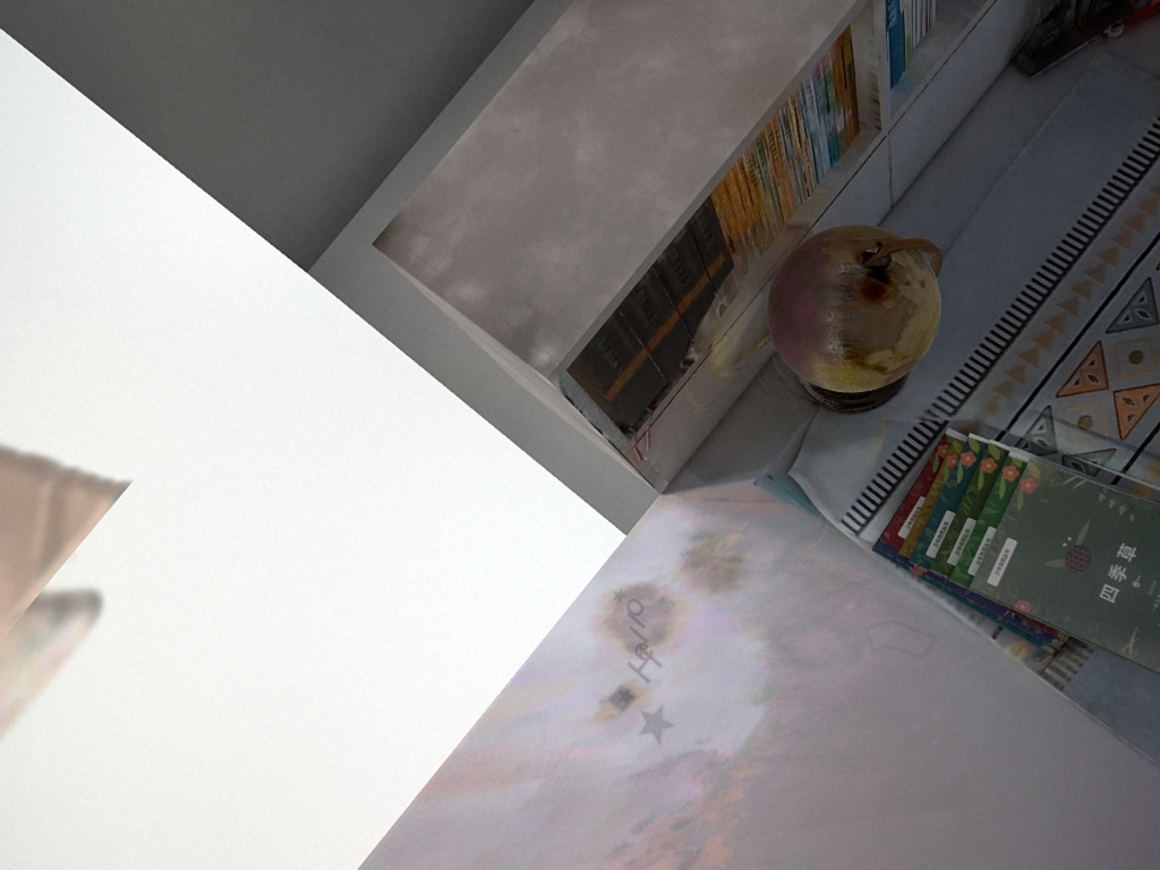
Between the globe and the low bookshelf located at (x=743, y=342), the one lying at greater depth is the low bookshelf.
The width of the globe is 19 cm.
